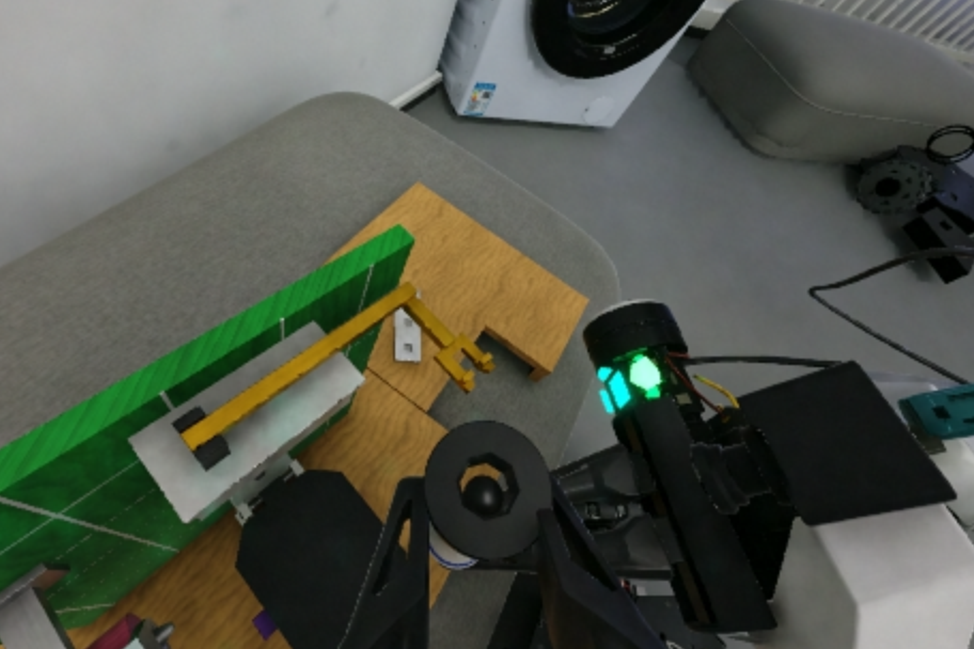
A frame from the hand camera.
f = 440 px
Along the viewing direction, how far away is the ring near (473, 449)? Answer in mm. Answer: 86 mm.
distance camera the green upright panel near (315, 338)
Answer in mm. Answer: It's about 161 mm away.
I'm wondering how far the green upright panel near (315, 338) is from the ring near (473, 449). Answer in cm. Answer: Roughly 9 cm in a straight line.
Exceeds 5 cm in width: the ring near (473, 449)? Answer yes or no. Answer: no
